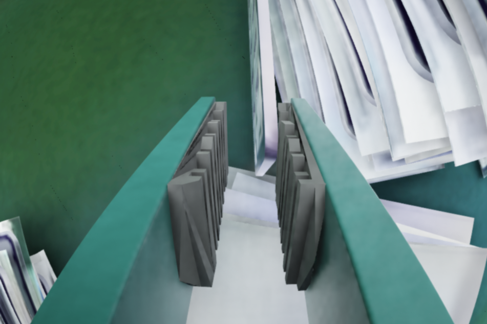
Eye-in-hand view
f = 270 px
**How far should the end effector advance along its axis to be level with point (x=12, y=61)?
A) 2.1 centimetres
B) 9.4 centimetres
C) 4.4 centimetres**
B

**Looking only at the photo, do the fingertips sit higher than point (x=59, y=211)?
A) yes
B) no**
A

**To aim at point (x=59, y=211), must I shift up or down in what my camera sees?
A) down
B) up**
A

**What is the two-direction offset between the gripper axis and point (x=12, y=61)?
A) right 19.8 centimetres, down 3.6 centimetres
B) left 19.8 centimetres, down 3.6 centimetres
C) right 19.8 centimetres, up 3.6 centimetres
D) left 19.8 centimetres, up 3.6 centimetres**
D

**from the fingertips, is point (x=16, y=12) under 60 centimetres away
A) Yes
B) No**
A

